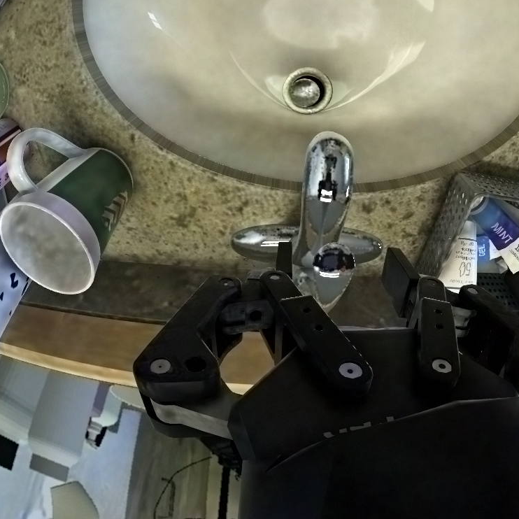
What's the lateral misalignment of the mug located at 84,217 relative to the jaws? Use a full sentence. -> Taken left-right from the claw, the mug located at 84,217 is located 16.9 cm left.
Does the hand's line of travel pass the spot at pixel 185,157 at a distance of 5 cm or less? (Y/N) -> N.
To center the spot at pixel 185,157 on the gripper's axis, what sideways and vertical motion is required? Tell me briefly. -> Move the gripper 11.7 cm left and 4.3 cm up.
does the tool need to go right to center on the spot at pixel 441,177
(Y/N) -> Y.
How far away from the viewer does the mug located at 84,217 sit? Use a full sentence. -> The range from the camera to the mug located at 84,217 is 18.6 cm.
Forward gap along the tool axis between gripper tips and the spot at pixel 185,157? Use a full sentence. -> The approach depth from the fingertips to the spot at pixel 185,157 is about 11.9 cm.
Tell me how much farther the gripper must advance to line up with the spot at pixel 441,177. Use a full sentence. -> Looking down the gripper's axis, the fingertips are behind the spot at pixel 441,177 by 12.0 cm.
